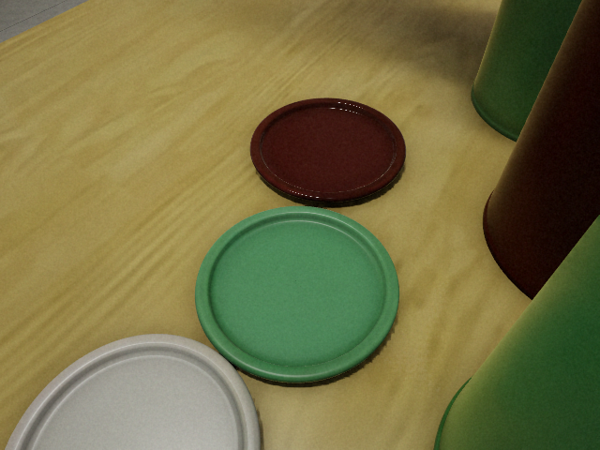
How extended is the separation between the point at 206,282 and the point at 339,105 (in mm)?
145

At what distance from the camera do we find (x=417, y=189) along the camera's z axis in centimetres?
23.4

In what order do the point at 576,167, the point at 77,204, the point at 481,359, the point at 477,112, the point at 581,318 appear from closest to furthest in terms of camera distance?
the point at 581,318, the point at 576,167, the point at 481,359, the point at 77,204, the point at 477,112

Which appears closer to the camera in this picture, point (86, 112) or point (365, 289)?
point (365, 289)

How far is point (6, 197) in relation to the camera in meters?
0.235

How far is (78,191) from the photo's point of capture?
0.777 feet

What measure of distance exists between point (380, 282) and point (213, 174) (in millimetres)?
110

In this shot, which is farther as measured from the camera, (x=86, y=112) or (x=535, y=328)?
(x=86, y=112)

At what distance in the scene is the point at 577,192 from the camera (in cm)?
15.1

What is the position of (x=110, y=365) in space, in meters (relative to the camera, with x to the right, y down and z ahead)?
(-0.074, 0.054, 0.172)

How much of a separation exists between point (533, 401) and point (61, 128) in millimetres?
283

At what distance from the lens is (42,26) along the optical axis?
1.168 ft

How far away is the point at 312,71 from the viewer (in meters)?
0.309

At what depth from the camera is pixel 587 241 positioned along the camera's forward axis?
0.080 m

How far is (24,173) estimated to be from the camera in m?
0.246

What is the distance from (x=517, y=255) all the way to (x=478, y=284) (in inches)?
0.81

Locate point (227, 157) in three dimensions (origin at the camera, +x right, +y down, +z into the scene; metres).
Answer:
(-0.041, -0.038, 0.252)
